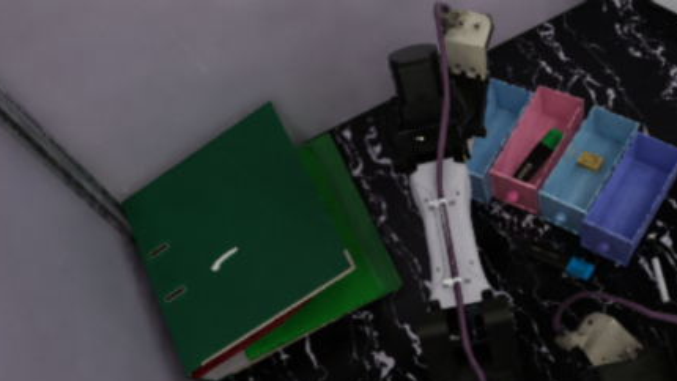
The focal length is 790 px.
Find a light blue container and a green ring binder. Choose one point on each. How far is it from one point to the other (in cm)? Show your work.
Light blue container: at (558, 192), depth ~ 120.2 cm
Green ring binder: at (274, 249), depth ~ 110.4 cm
Difference in the image plane ~ 42.1 cm
Depth difference = 120.2 - 110.4 = 9.8 cm
Straight-line distance = sqrt(difference in the image plane**2 + depth difference**2) = sqrt(42.1**2 + 9.8**2) = 43.2 cm
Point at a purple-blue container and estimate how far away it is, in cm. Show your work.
Position in the image: (638, 175)
Edges: (599, 253), (661, 141)
Apparent size = sqrt((661 - 599)**2 + (253 - 141)**2) = 128 px
Real size ~ 19.0 cm
Distance = focal length * real size / apparent size = 790 * 19.0 / 128 = 117.3 cm
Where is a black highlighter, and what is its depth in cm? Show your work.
Position in the image: (551, 260)
Edges: (524, 245), (568, 264)
Apparent size = sqrt((568 - 524)**2 + (264 - 245)**2) = 48 px
Real size ~ 7.0 cm
Distance = focal length * real size / apparent size = 790 * 7.0 / 48 = 115.2 cm
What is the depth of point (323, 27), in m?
1.14
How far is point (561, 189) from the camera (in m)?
1.20
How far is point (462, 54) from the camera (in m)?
0.96
